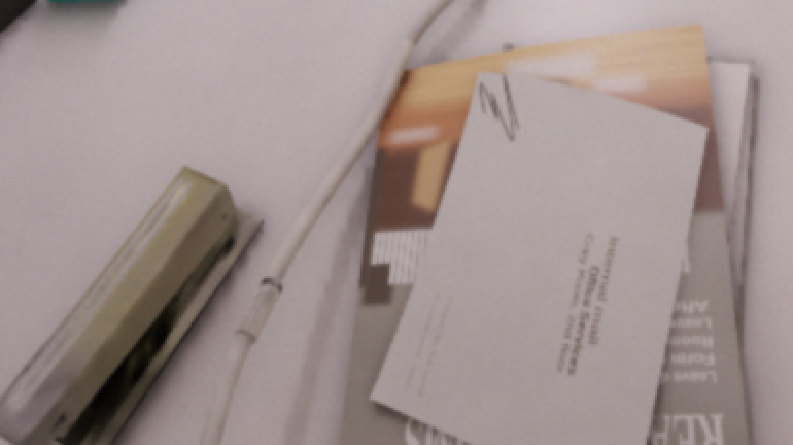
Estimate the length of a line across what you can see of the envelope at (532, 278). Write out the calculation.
Physical span ≈ 14.2 cm
Edges: (426, 243), (669, 324)
Span in pixels = sqrt((669 - 426)^2 + (324 - 243)^2) = 256 px
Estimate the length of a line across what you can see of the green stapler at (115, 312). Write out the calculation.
Physical span ≈ 6.4 cm
Edges: (84, 291), (174, 353)
Span in pixels = sqrt((174 - 84)^2 + (353 - 291)^2) = 109 px
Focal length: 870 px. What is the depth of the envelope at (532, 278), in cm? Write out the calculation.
Depth = focal length * physical span / span in pixels = 870 * 14.2 / 256 = 48.3 cm
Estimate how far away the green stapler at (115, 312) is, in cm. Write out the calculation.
Depth = focal length * physical span / span in pixels = 870 * 6.4 / 109 = 51.1 cm
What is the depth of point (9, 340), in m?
0.555
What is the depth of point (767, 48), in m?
0.563
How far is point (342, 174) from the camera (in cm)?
53.1
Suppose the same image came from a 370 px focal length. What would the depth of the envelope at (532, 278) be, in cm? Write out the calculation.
Depth = focal length * physical span / span in pixels = 370 * 14.2 / 256 = 20.5 cm
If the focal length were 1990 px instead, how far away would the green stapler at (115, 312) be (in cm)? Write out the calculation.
Depth = focal length * physical span / span in pixels = 1990 * 6.4 / 109 = 116.8 cm
